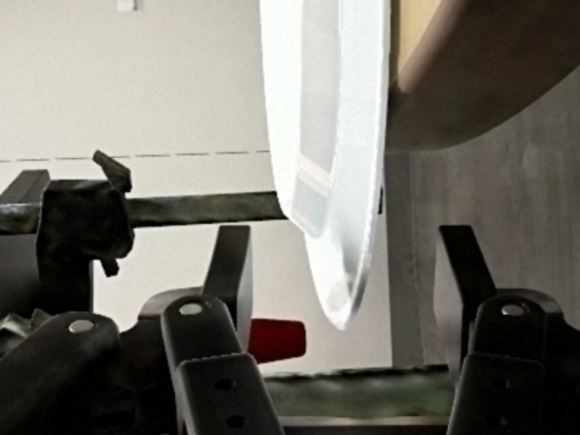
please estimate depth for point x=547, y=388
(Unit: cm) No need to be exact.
~16 cm
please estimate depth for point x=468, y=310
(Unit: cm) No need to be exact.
~17 cm
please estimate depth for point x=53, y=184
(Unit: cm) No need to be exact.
~44 cm
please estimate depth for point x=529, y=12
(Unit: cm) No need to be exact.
~12 cm
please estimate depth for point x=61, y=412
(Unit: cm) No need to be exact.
~16 cm
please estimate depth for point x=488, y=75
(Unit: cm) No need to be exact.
~15 cm
